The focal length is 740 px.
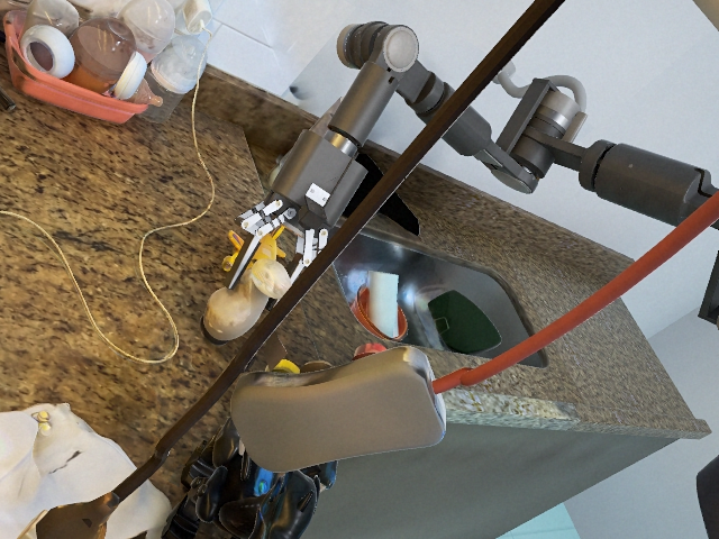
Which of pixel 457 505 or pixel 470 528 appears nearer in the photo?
pixel 457 505

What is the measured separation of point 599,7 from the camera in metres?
1.334

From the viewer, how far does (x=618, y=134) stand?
1679 millimetres

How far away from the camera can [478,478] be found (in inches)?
66.67

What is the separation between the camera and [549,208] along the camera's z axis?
1.846m

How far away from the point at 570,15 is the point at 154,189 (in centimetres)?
81.3

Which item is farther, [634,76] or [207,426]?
[634,76]

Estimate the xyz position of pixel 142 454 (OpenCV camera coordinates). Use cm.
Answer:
(-21.6, 18.4, 73.4)

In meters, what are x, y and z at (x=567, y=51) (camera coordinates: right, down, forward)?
(0.396, -0.415, 1.401)

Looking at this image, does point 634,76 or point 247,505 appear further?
point 634,76

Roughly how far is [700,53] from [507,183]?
2.378 ft

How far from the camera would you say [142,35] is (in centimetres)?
97.2

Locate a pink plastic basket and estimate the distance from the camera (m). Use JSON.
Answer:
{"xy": [74, 99], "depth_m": 0.955}

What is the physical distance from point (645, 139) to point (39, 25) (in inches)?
53.21

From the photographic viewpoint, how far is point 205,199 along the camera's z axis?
1.065 m

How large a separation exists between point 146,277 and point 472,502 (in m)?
1.262

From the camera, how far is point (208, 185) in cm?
109.1

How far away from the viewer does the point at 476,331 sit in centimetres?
160.1
